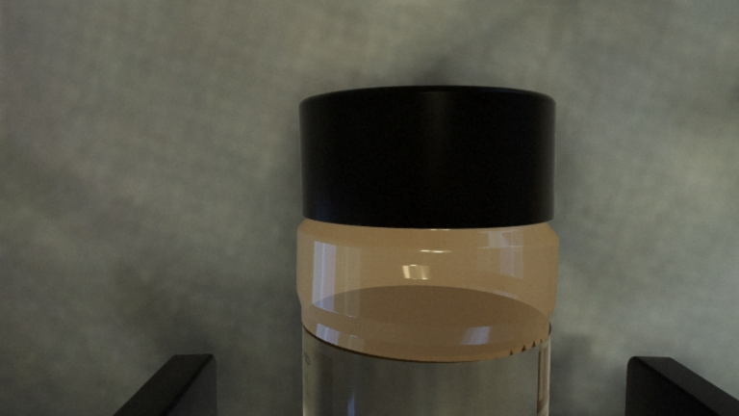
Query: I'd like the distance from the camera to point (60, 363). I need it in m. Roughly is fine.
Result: 0.12 m
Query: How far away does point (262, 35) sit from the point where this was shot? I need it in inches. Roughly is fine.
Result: 4 in
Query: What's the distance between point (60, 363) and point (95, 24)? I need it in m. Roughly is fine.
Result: 0.07 m
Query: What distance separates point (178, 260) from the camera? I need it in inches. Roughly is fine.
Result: 5 in
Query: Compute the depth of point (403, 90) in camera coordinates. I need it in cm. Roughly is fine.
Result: 7 cm
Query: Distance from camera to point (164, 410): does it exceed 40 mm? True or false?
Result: true
